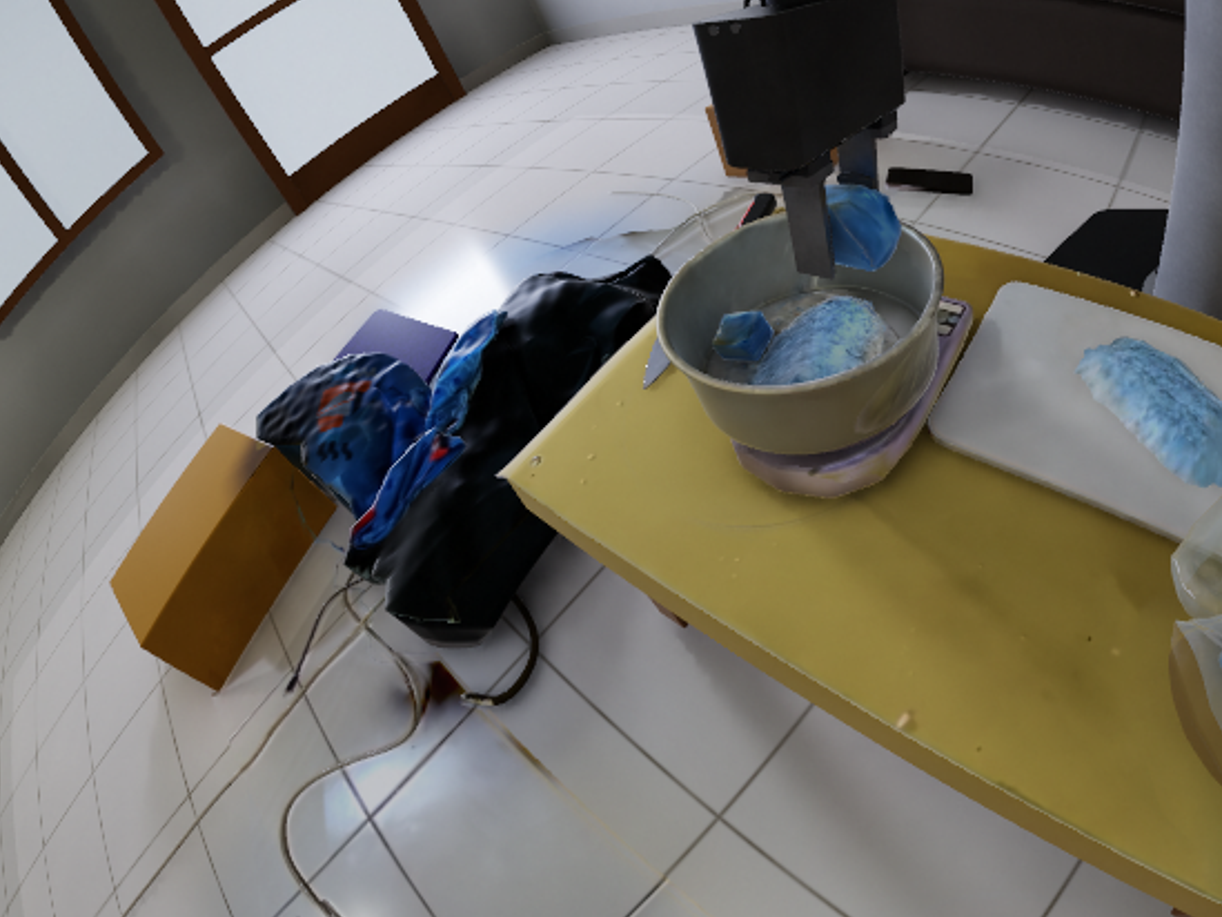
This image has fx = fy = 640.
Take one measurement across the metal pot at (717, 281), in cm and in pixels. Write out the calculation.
True size ~ 18.9 cm
Edge pixels: (657, 323), (939, 344)
Size in pixels = sqrt((939 - 657)**2 + (344 - 323)**2) = 283 px
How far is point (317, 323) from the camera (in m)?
1.563
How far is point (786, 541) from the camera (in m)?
0.414
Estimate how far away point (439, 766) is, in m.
0.653
